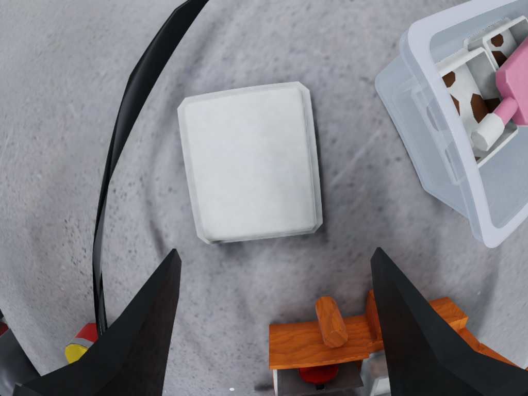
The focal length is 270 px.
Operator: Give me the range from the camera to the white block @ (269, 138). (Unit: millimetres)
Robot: Close to 123 mm.
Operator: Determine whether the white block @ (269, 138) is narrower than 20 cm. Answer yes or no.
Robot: Yes.
